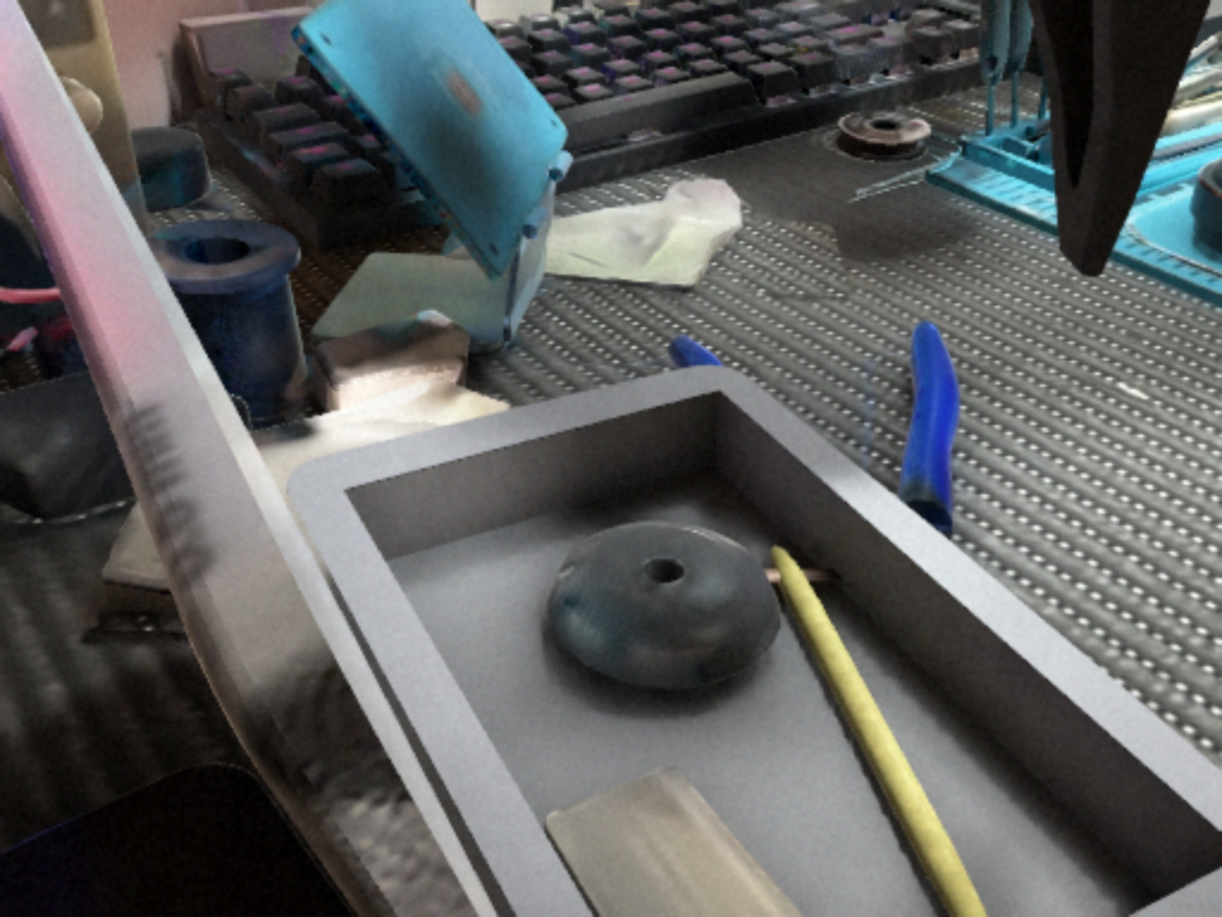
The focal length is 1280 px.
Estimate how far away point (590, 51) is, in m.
0.545
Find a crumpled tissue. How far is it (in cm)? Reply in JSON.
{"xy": [631, 254], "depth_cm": 43.1}
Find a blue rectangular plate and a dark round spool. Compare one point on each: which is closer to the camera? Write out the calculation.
Blue rectangular plate: at (492, 132), depth ≈ 38.0 cm
Dark round spool: at (652, 583), depth ≈ 26.1 cm
Compare the depths: 26.1 < 38.0
Answer: dark round spool
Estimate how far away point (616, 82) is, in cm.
52.1
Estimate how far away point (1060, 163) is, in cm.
23.5
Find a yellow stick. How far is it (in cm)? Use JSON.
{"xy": [869, 741], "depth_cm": 23.8}
